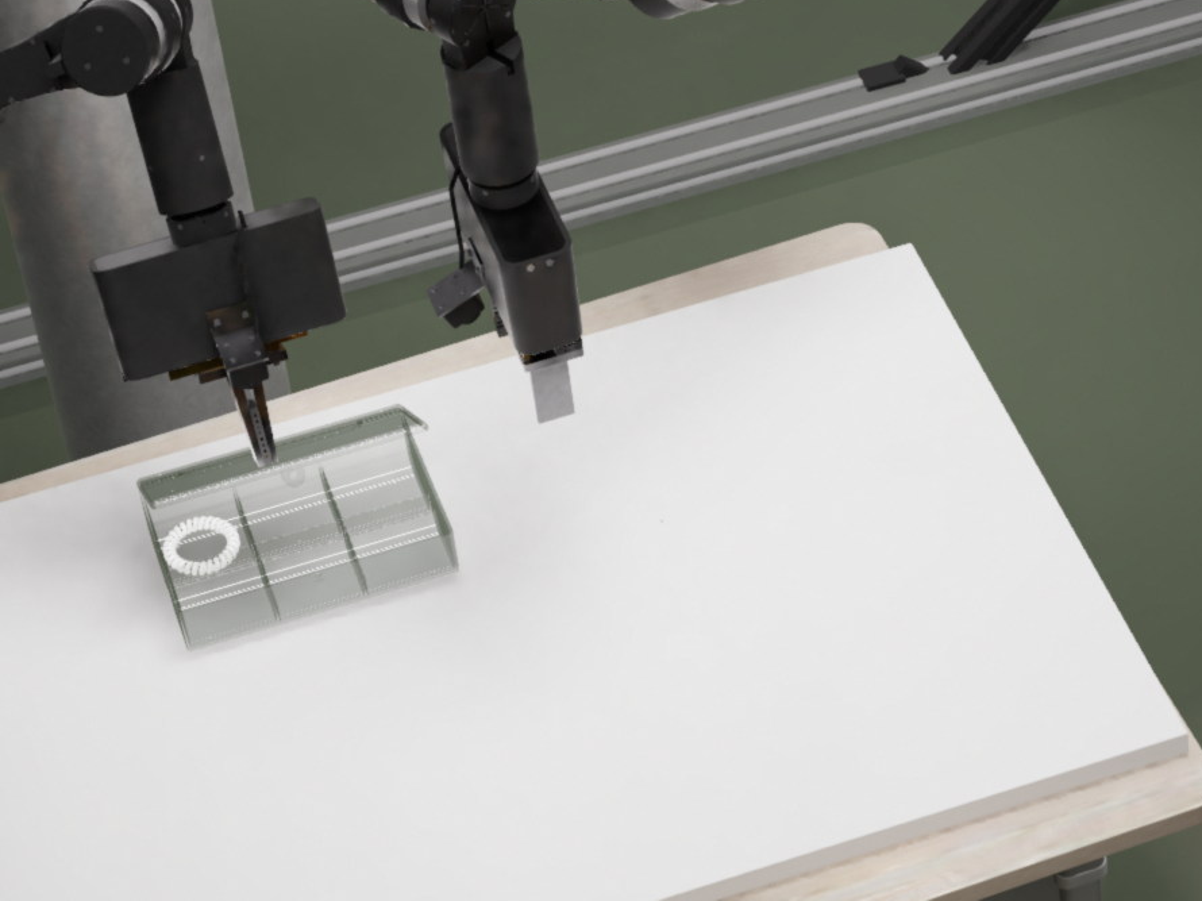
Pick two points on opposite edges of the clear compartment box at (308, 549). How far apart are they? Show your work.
Physical size: about 12.1 cm
Edges: (277, 439), (326, 611)
Size in pixels = sqrt((326 - 277)^2 + (611 - 439)^2) = 179 px
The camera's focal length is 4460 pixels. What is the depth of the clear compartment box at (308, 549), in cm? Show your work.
Distance = focal length * physical size / size in pixels = 4460 * 12.1 / 179 = 301.5 cm
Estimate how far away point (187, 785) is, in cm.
275.8
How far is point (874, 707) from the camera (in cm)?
275.4
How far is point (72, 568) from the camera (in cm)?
291.5
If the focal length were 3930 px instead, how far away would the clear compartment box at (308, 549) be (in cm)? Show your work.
Distance = focal length * physical size / size in pixels = 3930 * 12.1 / 179 = 265.7 cm
